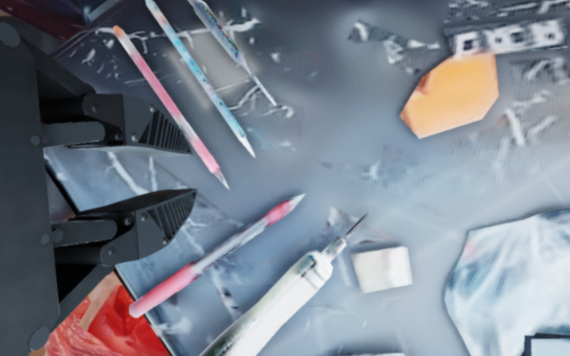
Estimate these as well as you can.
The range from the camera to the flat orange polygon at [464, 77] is 21.1cm.
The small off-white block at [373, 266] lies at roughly 21.3cm from the camera.
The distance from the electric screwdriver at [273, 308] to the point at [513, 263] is 18.3cm.
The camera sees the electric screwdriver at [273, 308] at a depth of 20.0cm.
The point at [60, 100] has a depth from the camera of 9.8cm.
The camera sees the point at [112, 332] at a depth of 71.2cm.
